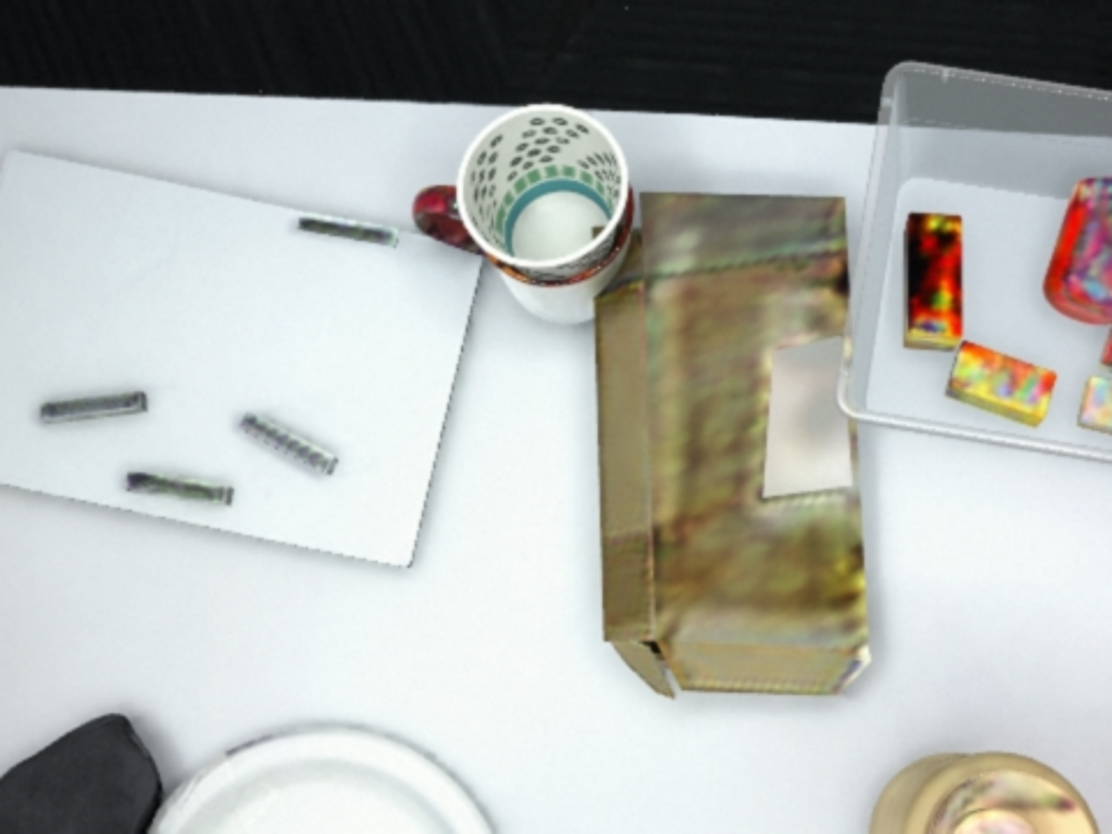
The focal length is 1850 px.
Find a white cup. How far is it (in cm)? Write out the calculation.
Position in the image: (520, 158)
Opposite edges: (468, 150), (616, 224)
Apparent span = sqrt((616 - 468)^2 + (224 - 150)^2) = 165 px
Real span: about 8.7 cm
Depth = focal length * real span / apparent span = 1850 * 8.7 / 165 = 97.5 cm
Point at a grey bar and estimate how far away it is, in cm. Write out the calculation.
Position in the image: (89, 408)
Opposite edges: (39, 413), (145, 401)
Apparent span = sqrt((145 - 39)^2 + (413 - 401)^2) = 107 px
Real span: about 6.2 cm
Depth = focal length * real span / apparent span = 1850 * 6.2 / 107 = 107.2 cm
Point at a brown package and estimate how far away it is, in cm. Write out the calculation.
Position in the image: (758, 455)
Opposite edges: (723, 195), (737, 692)
Apparent span = sqrt((737 - 723)^2 + (692 - 195)^2) = 497 px
Real span: about 27.4 cm
Depth = focal length * real span / apparent span = 1850 * 27.4 / 497 = 102.0 cm
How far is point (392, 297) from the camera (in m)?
1.088
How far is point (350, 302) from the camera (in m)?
1.088
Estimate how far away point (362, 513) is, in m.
1.063
